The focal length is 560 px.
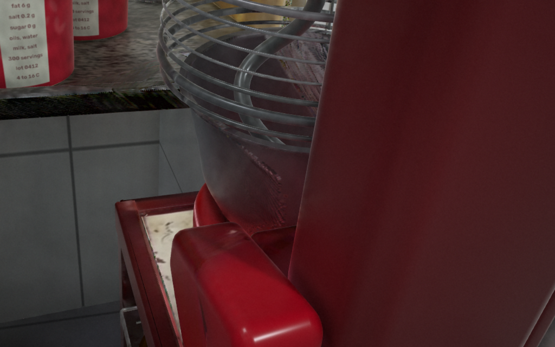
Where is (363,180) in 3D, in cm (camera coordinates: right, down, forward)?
(4.8, 0.4, 31.0)

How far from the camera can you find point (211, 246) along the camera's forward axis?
435 millimetres

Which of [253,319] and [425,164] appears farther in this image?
[253,319]

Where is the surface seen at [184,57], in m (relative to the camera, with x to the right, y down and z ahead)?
(-0.135, -0.167, 0.812)

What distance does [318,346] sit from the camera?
0.362 meters

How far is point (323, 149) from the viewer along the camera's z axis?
1.148 feet

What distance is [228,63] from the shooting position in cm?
63.3

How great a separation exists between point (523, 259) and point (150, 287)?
360mm

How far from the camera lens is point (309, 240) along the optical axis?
0.385 m

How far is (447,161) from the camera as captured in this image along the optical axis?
0.282 meters

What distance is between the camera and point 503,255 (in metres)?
0.352

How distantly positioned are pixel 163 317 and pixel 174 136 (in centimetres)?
72.2

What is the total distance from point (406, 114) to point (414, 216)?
0.059 metres

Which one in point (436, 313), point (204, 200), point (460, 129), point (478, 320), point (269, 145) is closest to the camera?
point (460, 129)

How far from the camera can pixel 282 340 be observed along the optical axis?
34.8 cm

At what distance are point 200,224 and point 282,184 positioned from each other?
125 millimetres

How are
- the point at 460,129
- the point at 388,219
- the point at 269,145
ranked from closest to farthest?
the point at 460,129 → the point at 388,219 → the point at 269,145

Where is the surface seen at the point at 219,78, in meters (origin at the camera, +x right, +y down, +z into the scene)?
(-0.065, -0.106, 0.628)

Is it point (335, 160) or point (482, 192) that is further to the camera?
point (335, 160)

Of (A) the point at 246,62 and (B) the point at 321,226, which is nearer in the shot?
(B) the point at 321,226

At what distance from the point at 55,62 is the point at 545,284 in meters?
0.571

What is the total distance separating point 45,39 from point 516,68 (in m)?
0.547

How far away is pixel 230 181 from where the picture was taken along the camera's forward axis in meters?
0.528
